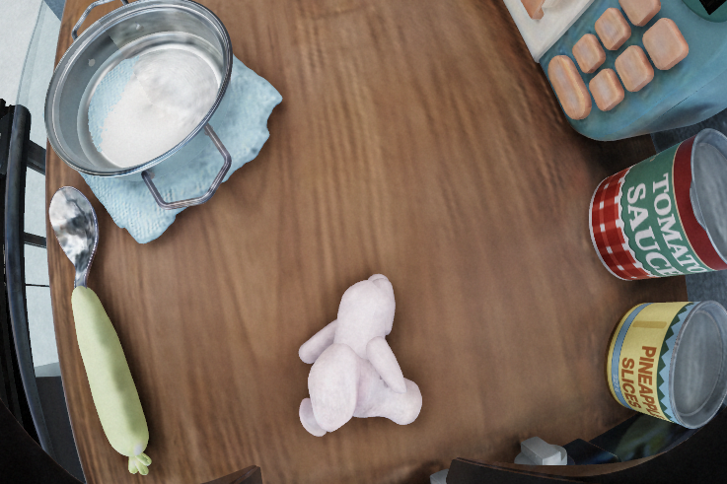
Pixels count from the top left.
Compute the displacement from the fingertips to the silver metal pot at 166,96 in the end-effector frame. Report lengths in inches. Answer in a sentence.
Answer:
Expressed in the hand's own frame, the displacement to the silver metal pot at 166,96 is 3.6 inches to the left, 4.7 inches up and 4.9 inches forward.
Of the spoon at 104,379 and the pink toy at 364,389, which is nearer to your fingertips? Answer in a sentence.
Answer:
Between the spoon and the pink toy at 364,389, the end effector is closest to the pink toy.
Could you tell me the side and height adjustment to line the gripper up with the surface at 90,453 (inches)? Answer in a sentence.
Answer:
The lateral and vertical move bringing the gripper in line with the surface at 90,453 is 5.4 inches to the left and 2.4 inches down.
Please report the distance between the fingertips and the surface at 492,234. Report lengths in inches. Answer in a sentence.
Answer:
Right now, the surface at 492,234 is 5.4 inches from the gripper tips.
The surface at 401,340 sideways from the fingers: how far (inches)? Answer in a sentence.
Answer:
The TCP must translate sideways to align with the surface at 401,340, by 1.1 inches to the right.
